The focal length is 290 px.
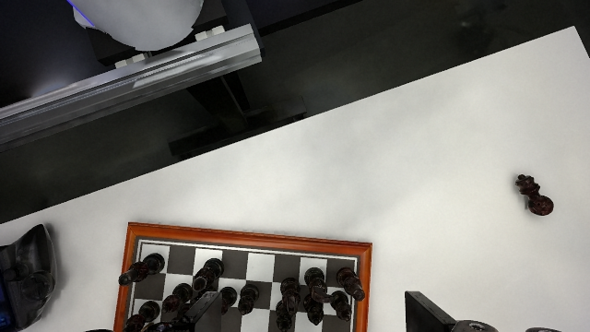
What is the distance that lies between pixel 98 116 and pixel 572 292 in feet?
2.480

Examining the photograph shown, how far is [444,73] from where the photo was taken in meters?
0.487

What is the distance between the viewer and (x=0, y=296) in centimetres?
39.7

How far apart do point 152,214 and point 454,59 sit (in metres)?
1.343

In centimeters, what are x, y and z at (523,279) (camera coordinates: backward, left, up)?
(-45.7, -35.9, -17.9)

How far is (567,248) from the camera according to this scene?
0.464 metres

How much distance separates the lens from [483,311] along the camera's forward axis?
1.478ft

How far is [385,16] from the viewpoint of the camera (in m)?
1.281

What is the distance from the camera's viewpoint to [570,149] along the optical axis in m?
0.480

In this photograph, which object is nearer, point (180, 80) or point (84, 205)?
point (180, 80)

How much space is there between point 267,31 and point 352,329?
0.463 metres

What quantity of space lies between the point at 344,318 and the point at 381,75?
43.63 inches

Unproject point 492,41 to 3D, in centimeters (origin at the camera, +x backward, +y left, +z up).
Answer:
(-128.3, -87.4, 54.8)

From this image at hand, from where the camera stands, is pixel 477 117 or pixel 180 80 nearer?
pixel 180 80

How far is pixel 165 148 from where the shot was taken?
1.197 metres

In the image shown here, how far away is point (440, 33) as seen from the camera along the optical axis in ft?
4.199

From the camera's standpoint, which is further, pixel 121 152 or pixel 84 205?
pixel 121 152
